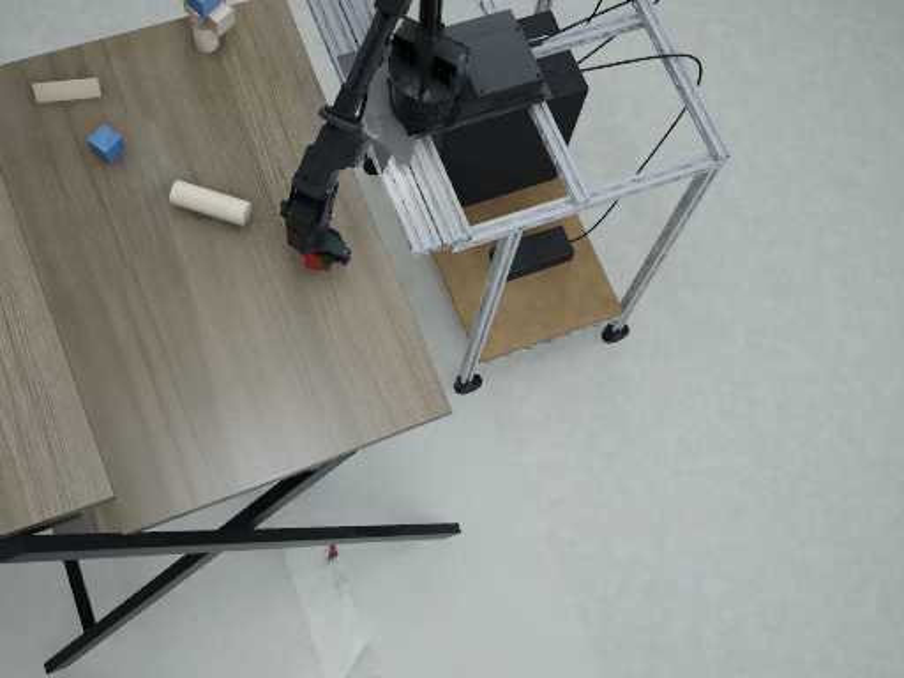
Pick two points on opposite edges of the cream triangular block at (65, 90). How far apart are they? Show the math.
True size ~ 8.2 cm
Endpoints: (33, 93), (100, 87)
Apparent size = sqrt((100 - 33)**2 + (93 - 87)**2) = 67 px
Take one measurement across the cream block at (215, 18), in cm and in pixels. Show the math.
True size ~ 5.5 cm
Endpoints: (190, 18), (234, 18)
Apparent size = 234 - 190 = 44 px
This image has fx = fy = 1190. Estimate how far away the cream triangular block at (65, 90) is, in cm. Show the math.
Depth = focal length * true size / apparent size = 1190 * 8.2 / 67 = 145.6 cm
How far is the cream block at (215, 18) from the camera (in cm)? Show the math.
Depth = focal length * true size / apparent size = 1190 * 5.5 / 44 = 148.8 cm
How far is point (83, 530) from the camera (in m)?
1.324
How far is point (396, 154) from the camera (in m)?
1.528
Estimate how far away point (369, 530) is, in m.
1.812
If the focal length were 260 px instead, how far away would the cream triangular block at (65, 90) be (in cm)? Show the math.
Depth = focal length * true size / apparent size = 260 * 8.2 / 67 = 31.8 cm
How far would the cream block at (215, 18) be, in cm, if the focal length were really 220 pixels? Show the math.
Depth = focal length * true size / apparent size = 220 * 5.5 / 44 = 27.5 cm
